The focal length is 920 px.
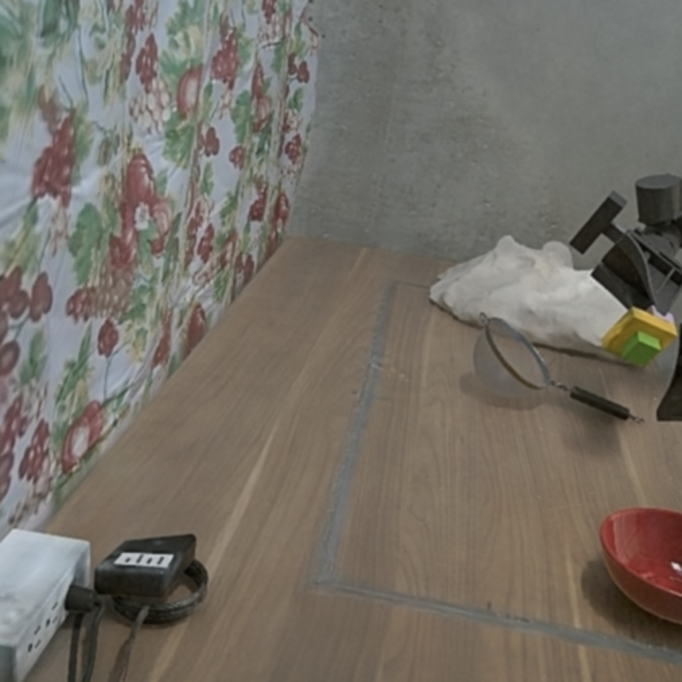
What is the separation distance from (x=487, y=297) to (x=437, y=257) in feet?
1.459

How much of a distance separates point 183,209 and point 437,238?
965mm

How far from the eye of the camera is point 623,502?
3.517ft

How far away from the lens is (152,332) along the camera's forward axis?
1110mm

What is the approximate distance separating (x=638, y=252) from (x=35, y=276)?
29.62 inches

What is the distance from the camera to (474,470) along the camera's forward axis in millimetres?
1099

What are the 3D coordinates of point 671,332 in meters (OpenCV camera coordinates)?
(0.405, -0.010, 1.114)

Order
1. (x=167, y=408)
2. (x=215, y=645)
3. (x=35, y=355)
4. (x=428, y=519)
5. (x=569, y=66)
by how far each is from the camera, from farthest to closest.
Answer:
(x=569, y=66) → (x=167, y=408) → (x=428, y=519) → (x=35, y=355) → (x=215, y=645)

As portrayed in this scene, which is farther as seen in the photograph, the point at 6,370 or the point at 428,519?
the point at 428,519

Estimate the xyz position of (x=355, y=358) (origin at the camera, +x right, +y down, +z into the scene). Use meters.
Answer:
(0.023, 0.027, 1.391)

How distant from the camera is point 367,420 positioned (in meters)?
1.190

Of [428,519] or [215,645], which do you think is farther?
[428,519]

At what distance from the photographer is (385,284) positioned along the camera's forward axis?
1.780 meters

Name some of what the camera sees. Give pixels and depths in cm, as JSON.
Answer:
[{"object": "yellow block", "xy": [651, 335], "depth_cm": 111.9}, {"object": "strainer", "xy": [498, 365], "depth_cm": 126.8}, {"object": "red bowl", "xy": [669, 546], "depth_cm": 94.4}]

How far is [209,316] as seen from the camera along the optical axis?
1.449 meters

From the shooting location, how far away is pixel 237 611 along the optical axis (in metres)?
0.791

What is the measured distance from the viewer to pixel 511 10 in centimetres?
183.6

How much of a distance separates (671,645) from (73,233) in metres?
0.667
